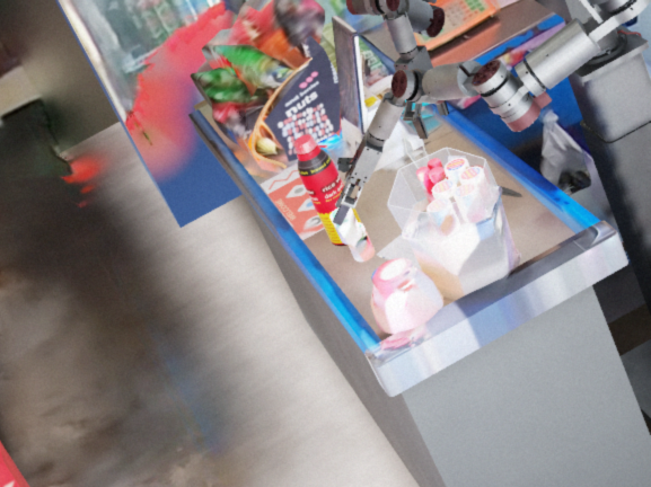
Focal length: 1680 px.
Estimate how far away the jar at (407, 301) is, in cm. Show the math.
Actual size ≈ 14.5 cm
Opposite edges: (374, 316), (437, 288)
Apparent size = √((437 − 374)² + (316 − 288)²) = 69 px
Depth = focal length × actual size ÷ apparent size = 1680 × 14.5 ÷ 69 = 353.0 cm
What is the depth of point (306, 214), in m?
4.117
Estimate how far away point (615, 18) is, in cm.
321.5
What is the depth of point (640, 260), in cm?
400.9
